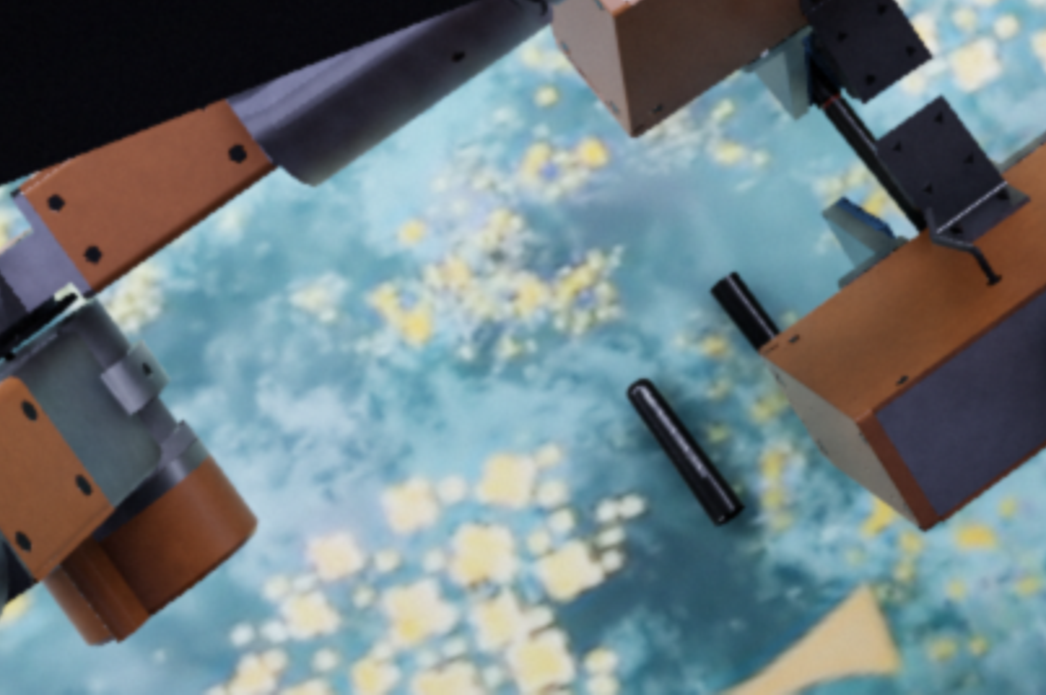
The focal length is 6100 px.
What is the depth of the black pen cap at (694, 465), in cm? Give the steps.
True span ≈ 5.6 cm
Edges: (636, 381), (731, 518)
Apparent span = √((731 − 636)² + (518 − 381)²) = 167 px
Distance = focal length × true span ÷ apparent span = 6100 × 5.6 ÷ 167 = 204.6 cm
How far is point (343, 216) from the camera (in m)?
2.085
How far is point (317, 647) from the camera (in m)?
2.039
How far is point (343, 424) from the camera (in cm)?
206.2
